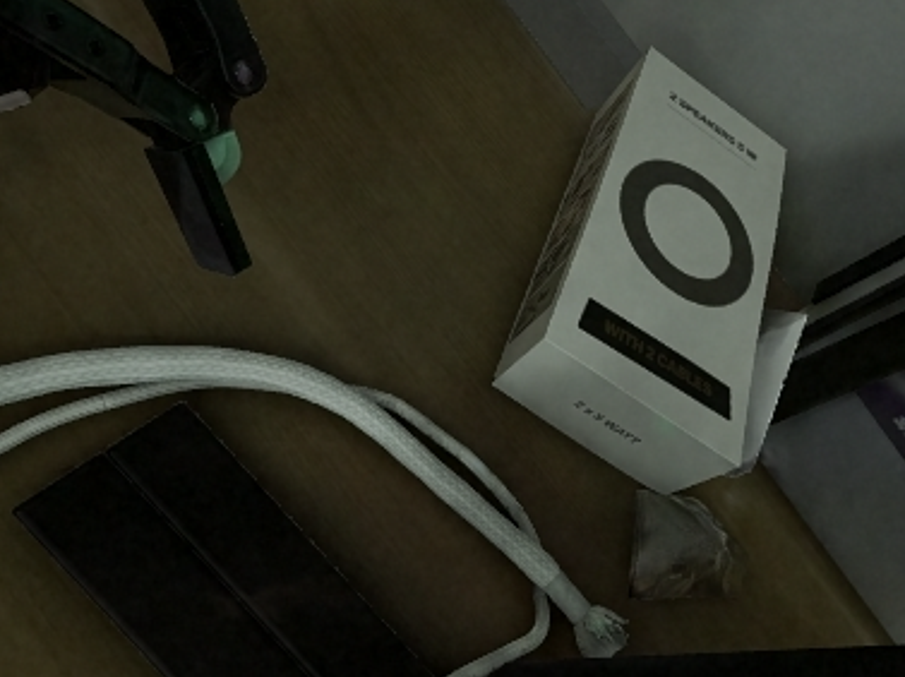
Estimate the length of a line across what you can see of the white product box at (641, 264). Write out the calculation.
Real size ≈ 14.0 cm
Endpoints: (552, 229), (803, 327)
Size in the image = √((803 − 552)² + (327 − 229)²) = 269 px
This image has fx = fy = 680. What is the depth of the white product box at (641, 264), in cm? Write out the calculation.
Depth = focal length × real size ÷ size in the image = 680 × 14.0 ÷ 269 = 35.4 cm
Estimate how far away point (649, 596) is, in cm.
32.9
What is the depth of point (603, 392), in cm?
30.3
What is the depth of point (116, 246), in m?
0.279
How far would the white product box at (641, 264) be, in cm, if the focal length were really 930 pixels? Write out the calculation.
Depth = focal length × real size ÷ size in the image = 930 × 14.0 ÷ 269 = 48.4 cm
